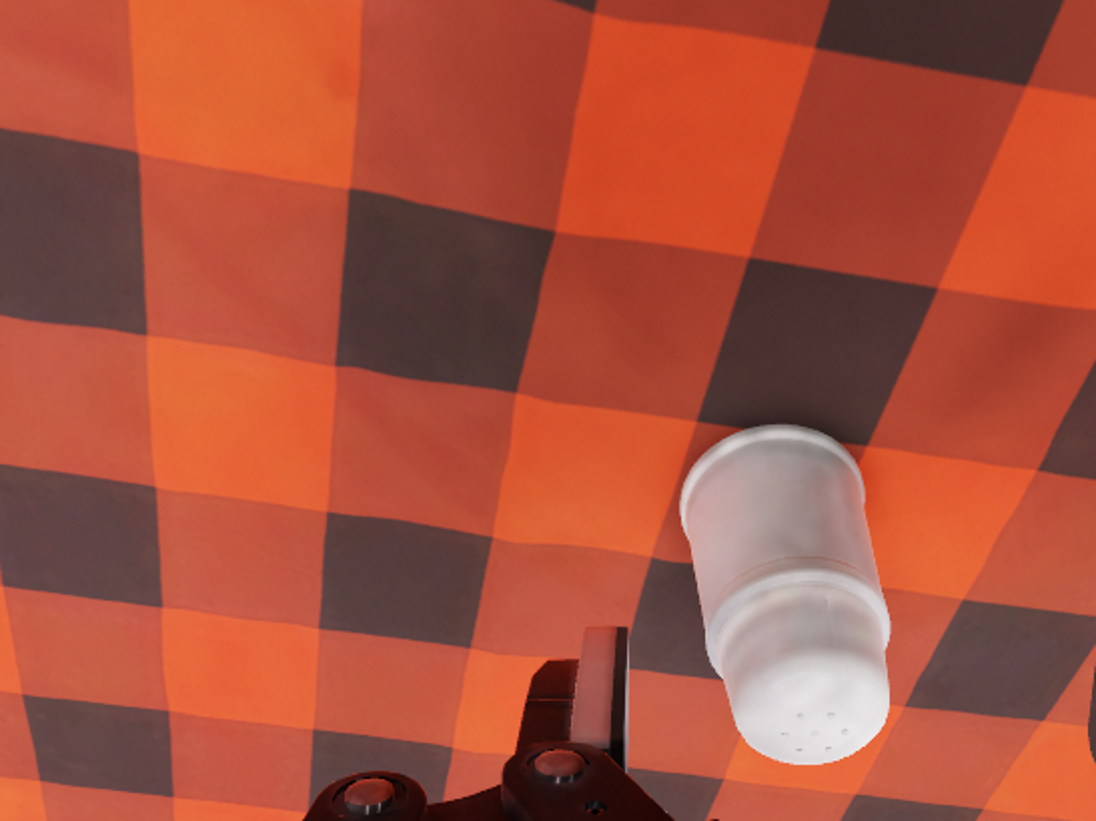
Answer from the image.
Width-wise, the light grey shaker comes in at 3.6 cm.
